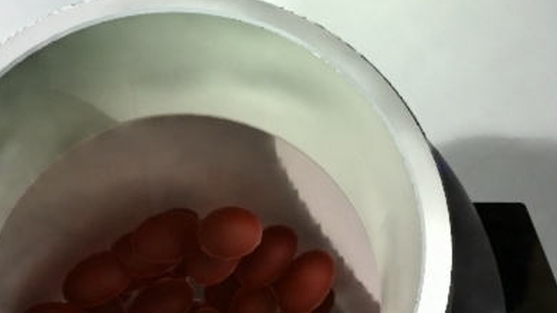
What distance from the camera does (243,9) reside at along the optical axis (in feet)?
0.206

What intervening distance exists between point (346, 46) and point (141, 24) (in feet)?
0.046

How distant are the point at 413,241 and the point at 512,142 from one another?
215 millimetres

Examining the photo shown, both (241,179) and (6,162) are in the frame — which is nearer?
(6,162)

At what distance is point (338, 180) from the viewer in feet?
0.247

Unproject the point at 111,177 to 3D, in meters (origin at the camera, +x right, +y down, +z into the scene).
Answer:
(-0.021, 0.003, 0.117)

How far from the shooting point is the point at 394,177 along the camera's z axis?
0.205 ft

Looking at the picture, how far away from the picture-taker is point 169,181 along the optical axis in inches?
4.90

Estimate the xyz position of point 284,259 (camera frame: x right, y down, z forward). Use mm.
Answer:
(1, 14, 130)

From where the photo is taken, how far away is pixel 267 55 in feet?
0.216

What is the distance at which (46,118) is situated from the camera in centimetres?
6.9

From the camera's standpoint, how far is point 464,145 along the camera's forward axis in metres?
0.266

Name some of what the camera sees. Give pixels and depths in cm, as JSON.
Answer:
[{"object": "softgel", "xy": [217, 240], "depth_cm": 11.6}]

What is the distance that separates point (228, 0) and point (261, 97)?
1.1 cm

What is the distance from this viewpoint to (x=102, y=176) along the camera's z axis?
0.378ft

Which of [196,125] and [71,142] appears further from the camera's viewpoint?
[196,125]
